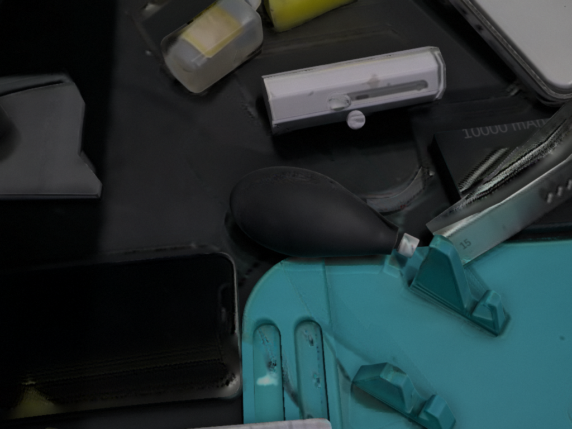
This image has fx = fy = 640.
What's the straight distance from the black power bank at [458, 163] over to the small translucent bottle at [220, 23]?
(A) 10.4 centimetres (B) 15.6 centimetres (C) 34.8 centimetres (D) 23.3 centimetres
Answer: B
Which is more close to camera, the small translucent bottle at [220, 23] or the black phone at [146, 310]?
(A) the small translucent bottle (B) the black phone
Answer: B
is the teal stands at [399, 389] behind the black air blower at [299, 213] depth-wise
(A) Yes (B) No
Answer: B
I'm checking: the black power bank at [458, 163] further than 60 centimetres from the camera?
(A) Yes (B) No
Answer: B
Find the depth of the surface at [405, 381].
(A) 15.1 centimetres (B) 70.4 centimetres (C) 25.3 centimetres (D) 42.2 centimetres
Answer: C
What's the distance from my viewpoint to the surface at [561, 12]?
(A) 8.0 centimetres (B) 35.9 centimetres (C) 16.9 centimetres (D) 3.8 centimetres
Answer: B
